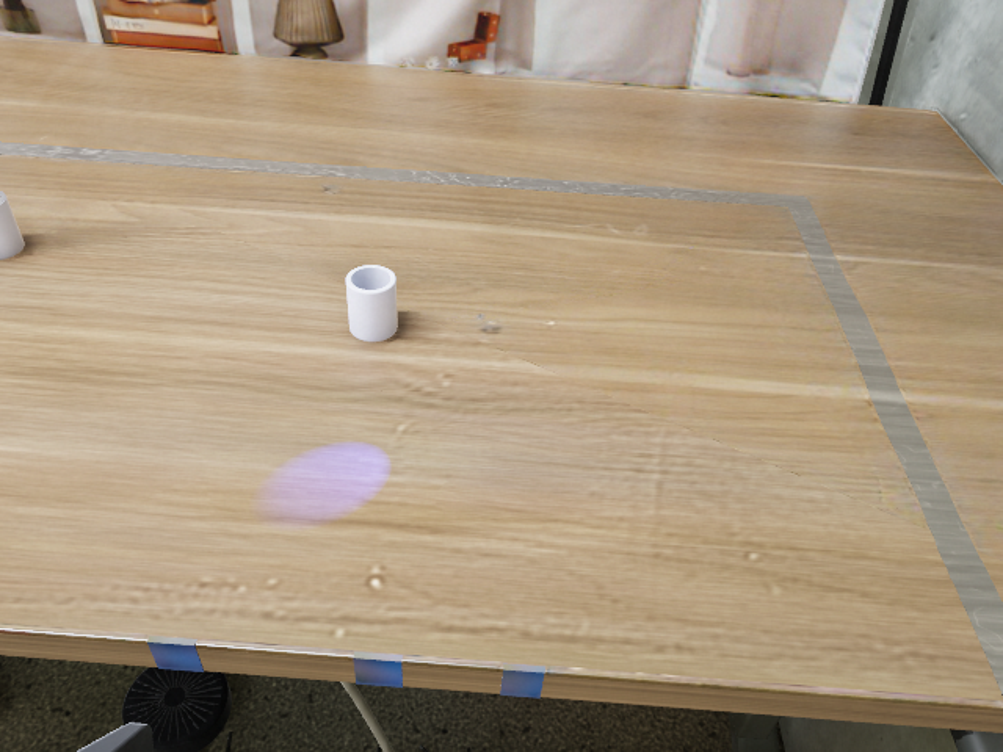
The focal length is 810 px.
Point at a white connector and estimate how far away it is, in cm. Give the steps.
Pixel: (367, 325)
Opposite edges: (370, 264), (373, 341)
Apparent span = √((373 − 370)² + (341 − 264)²) = 77 px
Physical span ≈ 5.2 cm
Distance from the camera = focal length × physical span ÷ apparent span = 810 × 5.2 ÷ 77 = 54.7 cm
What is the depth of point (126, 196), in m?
0.682
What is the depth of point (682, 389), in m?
0.541
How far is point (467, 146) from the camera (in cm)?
79.1
